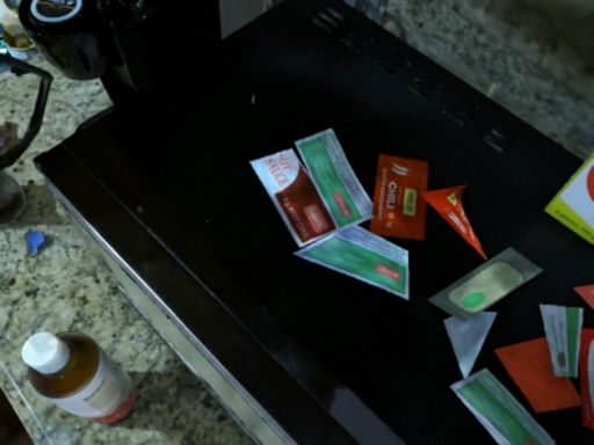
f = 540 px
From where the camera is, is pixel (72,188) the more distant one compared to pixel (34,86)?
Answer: nope
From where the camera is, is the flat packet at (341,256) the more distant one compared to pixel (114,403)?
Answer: nope
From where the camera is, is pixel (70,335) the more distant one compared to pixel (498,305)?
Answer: yep
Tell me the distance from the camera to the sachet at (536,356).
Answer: 0.376 meters
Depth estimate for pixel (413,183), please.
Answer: 0.442 meters
